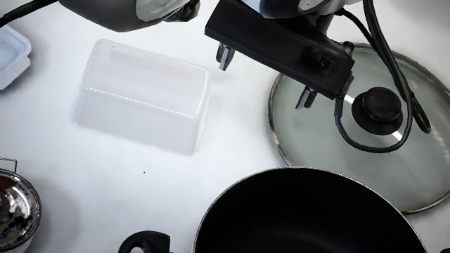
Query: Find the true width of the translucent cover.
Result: roughly 0.5 feet
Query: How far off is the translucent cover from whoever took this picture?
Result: roughly 4.2 feet
